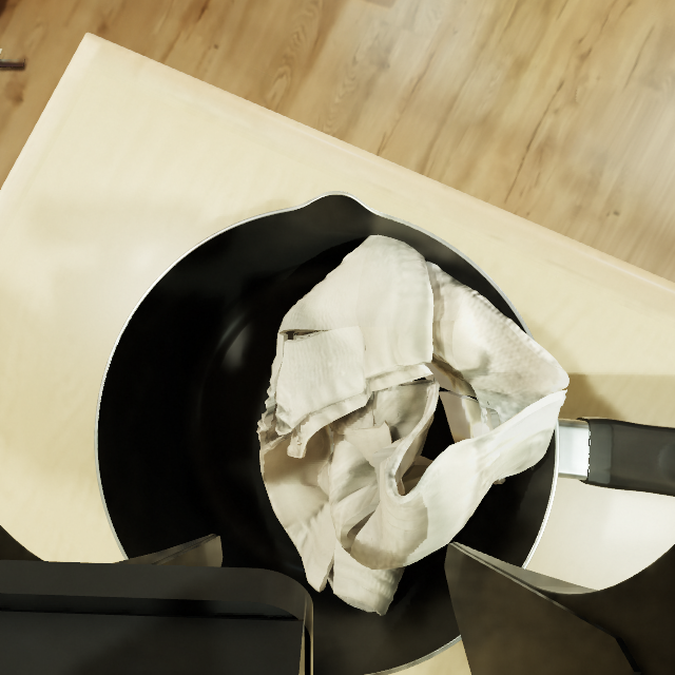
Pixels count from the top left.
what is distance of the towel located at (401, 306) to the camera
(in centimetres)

20.2 centimetres

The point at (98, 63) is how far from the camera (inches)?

13.3 inches

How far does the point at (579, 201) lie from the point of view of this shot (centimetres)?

103.9 centimetres

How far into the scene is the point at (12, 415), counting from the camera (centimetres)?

31.7 centimetres

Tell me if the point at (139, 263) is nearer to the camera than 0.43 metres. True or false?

true

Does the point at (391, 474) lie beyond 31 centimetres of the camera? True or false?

false

